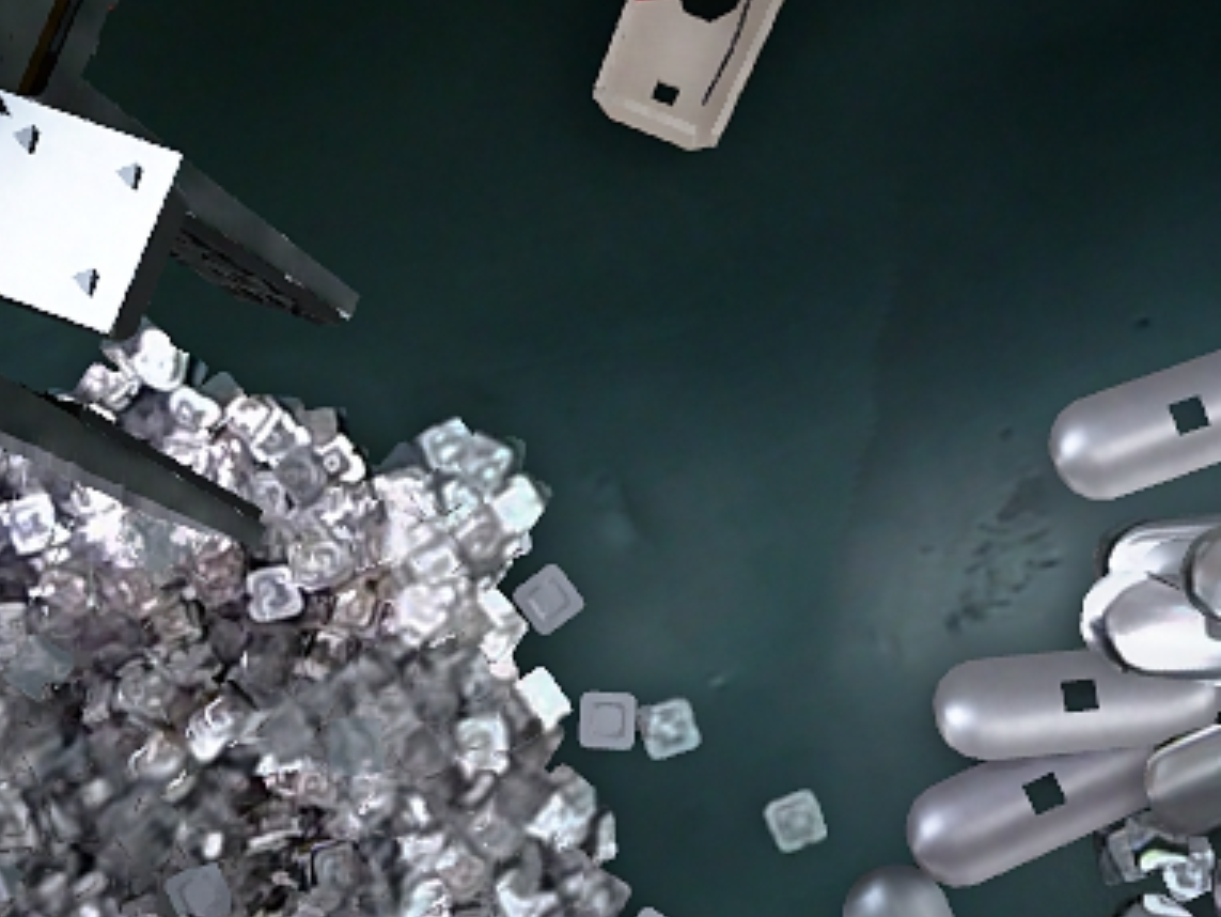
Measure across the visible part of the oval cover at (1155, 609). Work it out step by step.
Physical span ≈ 2.0 cm
Edges: (1147, 675), (1160, 574)
Span in pixels = √((1160 − 1147)² + (675 − 574)²) = 102 px
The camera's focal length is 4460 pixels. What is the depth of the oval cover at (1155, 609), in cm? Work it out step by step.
Distance = focal length × physical span / span in pixels = 4460 × 2.0 / 102 = 87.5 cm
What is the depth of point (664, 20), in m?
0.847
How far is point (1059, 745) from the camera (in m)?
0.832
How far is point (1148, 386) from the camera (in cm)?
84.8
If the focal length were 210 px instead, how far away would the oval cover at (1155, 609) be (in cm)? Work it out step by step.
Distance = focal length × physical span / span in pixels = 210 × 2.0 / 102 = 4.1 cm
